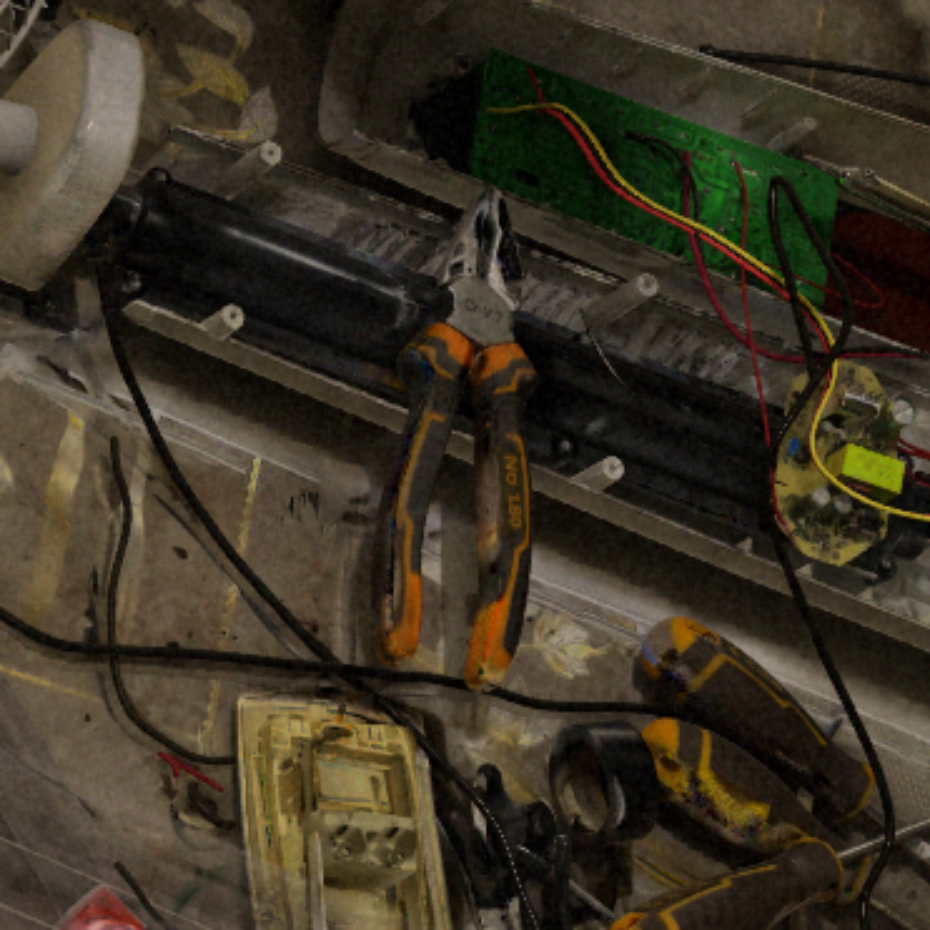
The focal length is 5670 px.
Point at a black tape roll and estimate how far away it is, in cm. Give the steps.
Location: (630, 778)
Edge pixels: (604, 719), (604, 847)
Size in the image = 847 - 719 = 128 px
Actual size: about 4.4 cm
Depth = focal length * actual size / size in the image = 5670 * 4.4 / 128 = 194.9 cm
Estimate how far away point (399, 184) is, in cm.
201.7
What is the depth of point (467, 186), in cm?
198.4
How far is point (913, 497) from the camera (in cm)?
202.9
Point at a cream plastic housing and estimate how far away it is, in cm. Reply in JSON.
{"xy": [304, 770], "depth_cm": 190.1}
